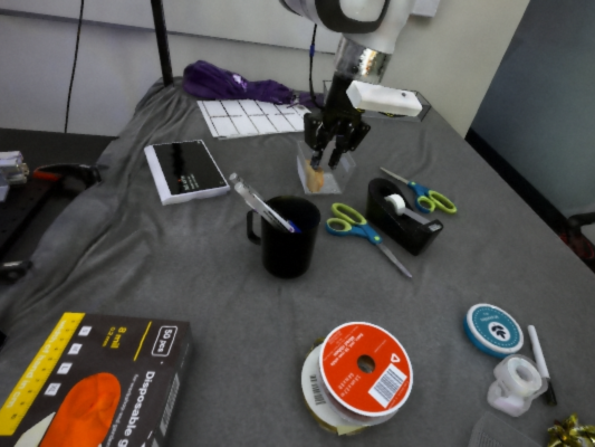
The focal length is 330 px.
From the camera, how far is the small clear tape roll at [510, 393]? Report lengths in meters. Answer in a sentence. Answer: The camera depth at the small clear tape roll at [510, 393] is 0.384 metres.
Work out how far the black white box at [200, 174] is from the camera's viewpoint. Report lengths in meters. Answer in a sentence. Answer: The camera is separated from the black white box at [200, 174] by 0.653 metres.
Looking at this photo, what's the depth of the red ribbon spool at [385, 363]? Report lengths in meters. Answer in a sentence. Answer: The distance between the lens and the red ribbon spool at [385, 363] is 0.345 metres.
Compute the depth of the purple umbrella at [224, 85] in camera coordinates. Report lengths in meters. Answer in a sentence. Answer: The purple umbrella at [224, 85] is at a depth of 0.933 metres.
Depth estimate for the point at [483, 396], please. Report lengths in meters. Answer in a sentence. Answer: The distance between the lens and the point at [483, 396] is 0.397 metres.
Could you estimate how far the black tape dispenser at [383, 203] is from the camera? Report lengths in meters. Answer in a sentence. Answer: The black tape dispenser at [383, 203] lies at roughly 0.587 metres from the camera.
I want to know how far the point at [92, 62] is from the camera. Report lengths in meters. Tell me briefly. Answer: The depth of the point at [92, 62] is 1.035 metres.
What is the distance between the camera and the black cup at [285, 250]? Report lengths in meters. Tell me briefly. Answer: The black cup at [285, 250] sits 0.449 metres from the camera.
